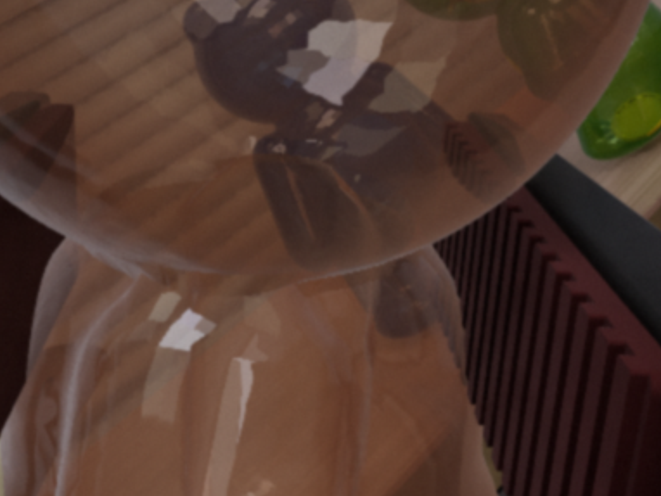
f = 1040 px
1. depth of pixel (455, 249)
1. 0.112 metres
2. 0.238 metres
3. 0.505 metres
1
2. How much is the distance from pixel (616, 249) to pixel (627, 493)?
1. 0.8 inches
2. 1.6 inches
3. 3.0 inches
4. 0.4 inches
1
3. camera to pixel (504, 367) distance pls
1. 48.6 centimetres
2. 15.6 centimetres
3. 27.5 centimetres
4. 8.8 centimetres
4
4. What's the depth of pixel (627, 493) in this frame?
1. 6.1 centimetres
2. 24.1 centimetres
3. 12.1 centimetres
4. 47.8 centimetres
1
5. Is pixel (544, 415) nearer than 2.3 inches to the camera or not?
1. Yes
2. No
2
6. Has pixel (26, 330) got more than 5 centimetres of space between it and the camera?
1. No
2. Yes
2
